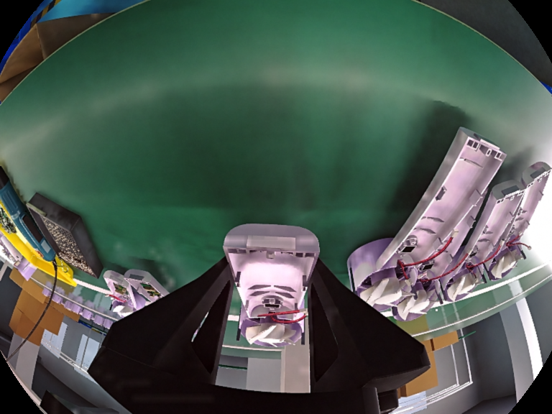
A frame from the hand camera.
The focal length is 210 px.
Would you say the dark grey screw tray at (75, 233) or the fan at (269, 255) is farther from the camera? the dark grey screw tray
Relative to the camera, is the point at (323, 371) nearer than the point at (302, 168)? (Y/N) Y
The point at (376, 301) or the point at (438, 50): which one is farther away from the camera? the point at (376, 301)
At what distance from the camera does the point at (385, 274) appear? 16.2 cm
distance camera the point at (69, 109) 8.7 cm
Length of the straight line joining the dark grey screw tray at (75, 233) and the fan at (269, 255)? 22.6 cm
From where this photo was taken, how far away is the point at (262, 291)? 15.2 cm
